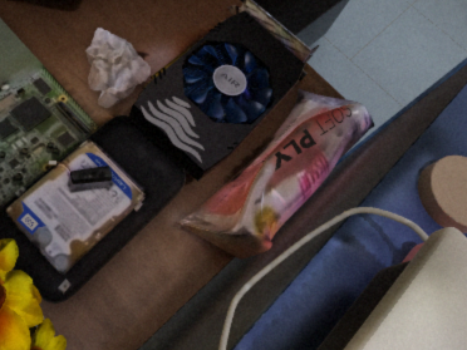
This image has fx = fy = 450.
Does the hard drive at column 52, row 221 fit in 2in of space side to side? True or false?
False

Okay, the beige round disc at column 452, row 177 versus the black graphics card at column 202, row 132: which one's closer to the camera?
The beige round disc

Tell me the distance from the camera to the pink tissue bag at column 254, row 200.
14.5in

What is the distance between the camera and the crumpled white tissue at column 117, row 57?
18.8in

